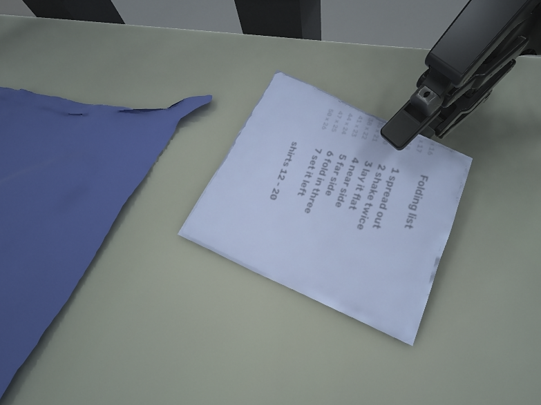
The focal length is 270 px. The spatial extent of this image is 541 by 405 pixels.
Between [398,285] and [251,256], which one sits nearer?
[398,285]

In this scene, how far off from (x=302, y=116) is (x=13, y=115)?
406 mm

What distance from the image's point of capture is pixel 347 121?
246mm

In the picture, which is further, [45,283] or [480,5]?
[45,283]

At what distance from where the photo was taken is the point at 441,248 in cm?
18.9

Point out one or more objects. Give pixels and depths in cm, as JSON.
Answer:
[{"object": "paper", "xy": [360, 225], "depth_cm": 21.2}]

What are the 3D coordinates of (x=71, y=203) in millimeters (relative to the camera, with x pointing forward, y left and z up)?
(313, 208, -4)

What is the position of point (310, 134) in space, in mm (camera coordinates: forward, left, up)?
(252, -40, 61)

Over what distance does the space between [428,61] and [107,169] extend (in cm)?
32.3

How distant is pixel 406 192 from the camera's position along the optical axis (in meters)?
0.211

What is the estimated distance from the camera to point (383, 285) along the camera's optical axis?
0.627 ft

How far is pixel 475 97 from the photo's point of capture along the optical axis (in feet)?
0.671

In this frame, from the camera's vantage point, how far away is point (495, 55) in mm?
171

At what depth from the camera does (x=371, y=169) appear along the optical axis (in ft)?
0.741

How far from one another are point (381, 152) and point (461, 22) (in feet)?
0.321

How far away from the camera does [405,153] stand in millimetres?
222

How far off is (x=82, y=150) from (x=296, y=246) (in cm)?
29.0

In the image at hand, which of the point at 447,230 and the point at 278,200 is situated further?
the point at 278,200
